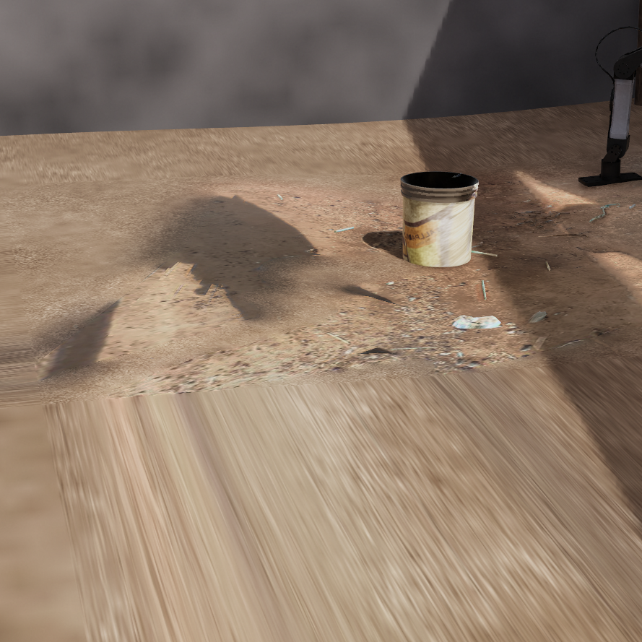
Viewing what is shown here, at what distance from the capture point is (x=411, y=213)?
4204mm

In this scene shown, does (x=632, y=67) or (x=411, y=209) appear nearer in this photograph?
(x=411, y=209)

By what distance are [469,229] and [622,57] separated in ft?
3.319

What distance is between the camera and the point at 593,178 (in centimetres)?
499.9

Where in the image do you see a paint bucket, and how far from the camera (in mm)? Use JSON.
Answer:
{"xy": [432, 196], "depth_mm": 4153}

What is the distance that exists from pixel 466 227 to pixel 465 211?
0.050 metres

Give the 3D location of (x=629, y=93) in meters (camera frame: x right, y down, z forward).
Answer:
(0.976, -0.720, 4.868)

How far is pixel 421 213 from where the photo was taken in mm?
4182

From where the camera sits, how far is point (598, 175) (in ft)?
16.501

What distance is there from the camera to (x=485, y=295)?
3983 millimetres

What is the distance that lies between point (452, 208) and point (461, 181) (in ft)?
0.551

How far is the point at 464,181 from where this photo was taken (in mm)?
4298

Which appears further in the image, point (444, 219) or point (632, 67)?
point (632, 67)

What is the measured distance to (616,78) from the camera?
4853mm

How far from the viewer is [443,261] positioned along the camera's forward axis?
4.215m

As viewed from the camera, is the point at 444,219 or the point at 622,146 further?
the point at 622,146

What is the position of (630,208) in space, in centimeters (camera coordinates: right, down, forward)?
(94.8, -34.5, 471.1)

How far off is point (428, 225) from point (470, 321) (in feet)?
1.598
